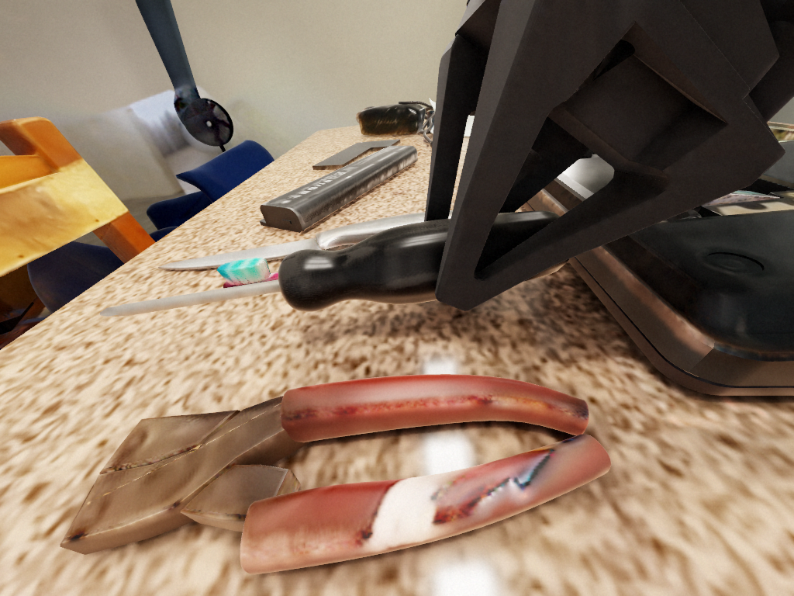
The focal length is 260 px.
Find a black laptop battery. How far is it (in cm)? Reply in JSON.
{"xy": [296, 212], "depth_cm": 20.0}
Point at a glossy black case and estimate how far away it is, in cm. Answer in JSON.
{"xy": [394, 119], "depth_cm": 50.5}
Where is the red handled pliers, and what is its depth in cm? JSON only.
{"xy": [278, 520], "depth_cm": 5.8}
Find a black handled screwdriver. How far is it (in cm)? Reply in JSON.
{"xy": [412, 276], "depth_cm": 9.2}
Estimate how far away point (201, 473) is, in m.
0.069
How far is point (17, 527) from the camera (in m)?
0.075
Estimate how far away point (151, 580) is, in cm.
6.3
